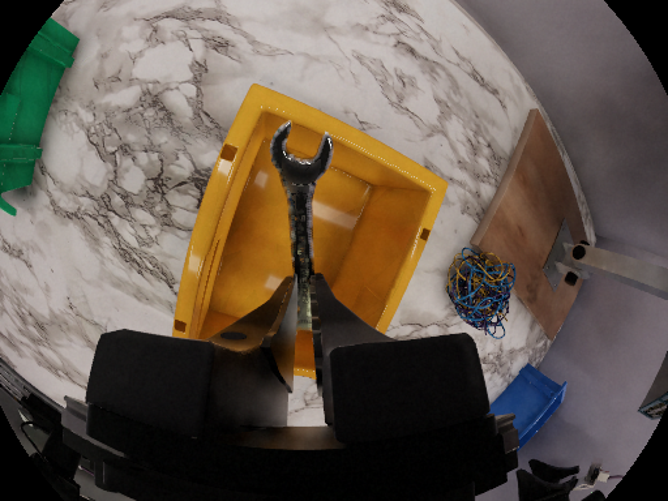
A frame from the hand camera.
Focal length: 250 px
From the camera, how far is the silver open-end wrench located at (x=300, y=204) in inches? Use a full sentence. The z-distance from the camera to the silver open-end wrench located at (x=300, y=204) is 4.3 inches.
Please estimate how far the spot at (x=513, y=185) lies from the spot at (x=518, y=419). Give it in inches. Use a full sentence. The actual distance between the spot at (x=513, y=185) and the spot at (x=518, y=419) is close to 17.9 inches.
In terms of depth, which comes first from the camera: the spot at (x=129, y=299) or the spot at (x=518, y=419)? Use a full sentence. Of the spot at (x=518, y=419) and the spot at (x=129, y=299), the one nearer the lens is the spot at (x=129, y=299).
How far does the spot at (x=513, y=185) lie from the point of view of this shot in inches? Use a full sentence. Looking through the camera, the spot at (x=513, y=185) is about 9.3 inches away.
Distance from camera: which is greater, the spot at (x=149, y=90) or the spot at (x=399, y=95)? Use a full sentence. Given the spot at (x=149, y=90) and the spot at (x=399, y=95), the farther one from the lens is the spot at (x=399, y=95).
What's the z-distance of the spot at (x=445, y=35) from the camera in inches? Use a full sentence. The camera sees the spot at (x=445, y=35) at a depth of 7.2 inches.
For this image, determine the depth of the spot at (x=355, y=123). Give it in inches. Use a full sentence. Looking through the camera, the spot at (x=355, y=123) is about 7.4 inches away.
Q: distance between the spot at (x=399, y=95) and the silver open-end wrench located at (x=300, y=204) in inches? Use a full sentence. The actual distance between the spot at (x=399, y=95) and the silver open-end wrench located at (x=300, y=204) is close to 6.3 inches.
